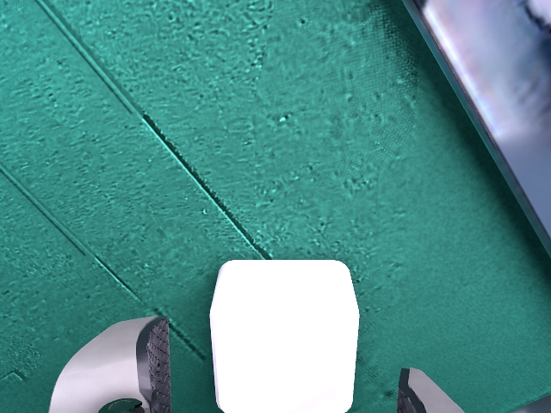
Point (191, 232): how much farther than point (394, 19) in cm? Number only.
Answer:
3.0
The small white charger at pixel (274, 349) is how far from the camera in cm? Number only.
Answer:
16.1
please estimate depth for point (390, 236)
In cm, please. Number only.
Answer:
17.2
Depth to point (66, 140), please. In cm, please. Number only.
Answer:
15.9
What distance separates point (193, 371) from the camera in cm? Number only.
Answer:
19.9
Give me the depth of point (76, 237). In cm, please. Number only.
Answer:
17.4
Find the depth of point (187, 208). In cm, please. Number only.
Answer:
16.9
Next, the distance between the small white charger at pixel (274, 349) and point (394, 19). In cm, please. Number only.
Answer:
11.0
